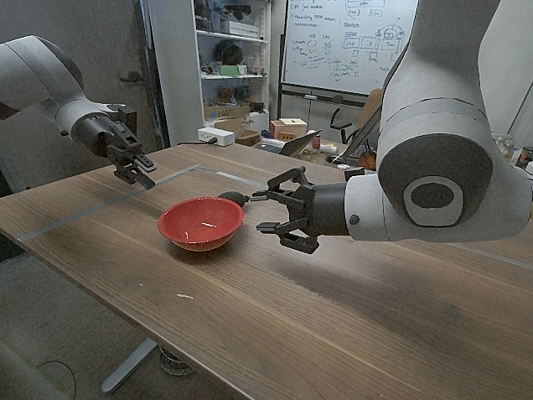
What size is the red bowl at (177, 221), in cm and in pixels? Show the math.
Real size: about 15.6 cm
Edges: (157, 224), (241, 224)
Size in pixels = 241 - 157 = 84 px
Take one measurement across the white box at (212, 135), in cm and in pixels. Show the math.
Real size: about 15.7 cm
Edges: (197, 132), (234, 141)
Size in pixels = sqrt((234 - 197)^2 + (141 - 132)^2) = 38 px
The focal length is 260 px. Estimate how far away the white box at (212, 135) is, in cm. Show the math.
Distance = focal length * real size / size in pixels = 260 * 15.7 / 38 = 107.4 cm
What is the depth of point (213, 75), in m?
2.06
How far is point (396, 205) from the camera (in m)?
0.24
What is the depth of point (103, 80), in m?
1.70
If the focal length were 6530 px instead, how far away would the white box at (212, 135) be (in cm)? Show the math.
Distance = focal length * real size / size in pixels = 6530 * 15.7 / 38 = 2697.9 cm
